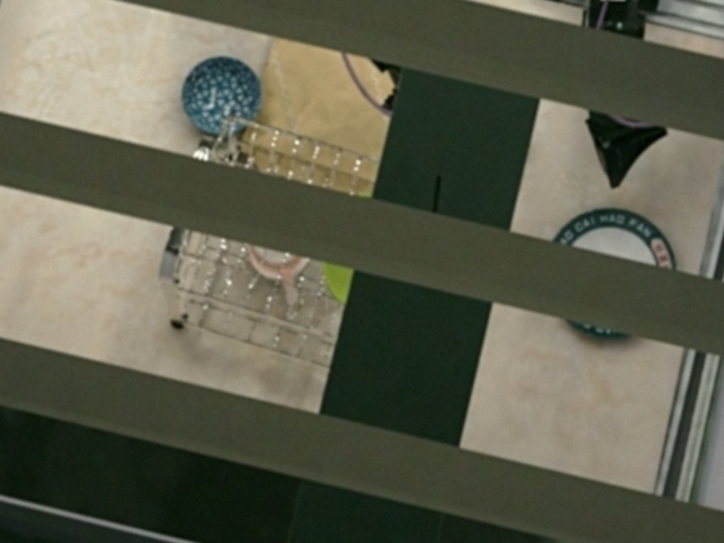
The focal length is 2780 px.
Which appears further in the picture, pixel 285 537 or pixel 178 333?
pixel 285 537

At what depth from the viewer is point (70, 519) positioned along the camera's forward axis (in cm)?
318.1

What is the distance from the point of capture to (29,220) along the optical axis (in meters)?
4.107

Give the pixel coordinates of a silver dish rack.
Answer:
[166, 282]

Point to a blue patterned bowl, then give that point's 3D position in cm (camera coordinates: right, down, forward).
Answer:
[239,91], at (-18.2, -26.7, 412.2)

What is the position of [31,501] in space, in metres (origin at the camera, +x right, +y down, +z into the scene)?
(-0.591, 0.410, 4.971)

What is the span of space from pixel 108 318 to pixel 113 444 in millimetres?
938

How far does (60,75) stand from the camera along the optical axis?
414.1 cm

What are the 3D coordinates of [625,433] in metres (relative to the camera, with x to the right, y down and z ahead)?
(0.384, 0.235, 4.055)

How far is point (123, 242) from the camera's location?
4.101 metres

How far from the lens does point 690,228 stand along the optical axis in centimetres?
410.2

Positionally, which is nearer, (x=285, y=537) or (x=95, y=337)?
(x=95, y=337)

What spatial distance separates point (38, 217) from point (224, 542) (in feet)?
3.435

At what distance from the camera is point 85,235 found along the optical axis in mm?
4103

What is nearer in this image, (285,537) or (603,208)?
(603,208)

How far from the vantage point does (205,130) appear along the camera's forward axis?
4067mm

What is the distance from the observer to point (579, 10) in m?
4.155

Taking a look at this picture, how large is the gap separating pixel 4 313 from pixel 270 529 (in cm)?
103.0

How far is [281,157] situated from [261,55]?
0.593 feet
